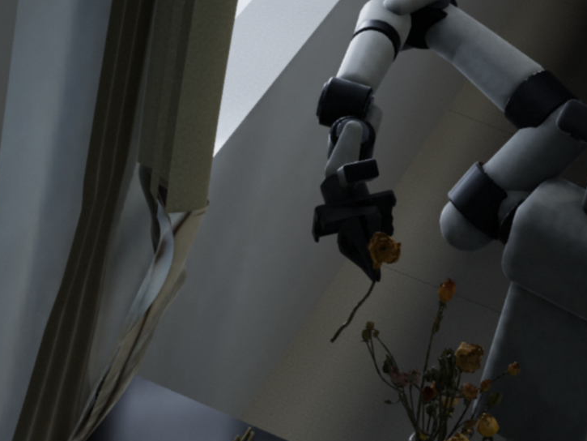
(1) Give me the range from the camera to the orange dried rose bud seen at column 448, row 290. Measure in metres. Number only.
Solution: 2.84
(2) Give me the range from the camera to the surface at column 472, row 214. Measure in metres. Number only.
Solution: 3.12
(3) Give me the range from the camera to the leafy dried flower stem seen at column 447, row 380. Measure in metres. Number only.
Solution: 2.82
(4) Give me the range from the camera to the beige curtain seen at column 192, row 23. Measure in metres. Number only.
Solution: 2.66
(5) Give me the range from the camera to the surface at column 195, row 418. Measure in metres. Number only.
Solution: 3.22
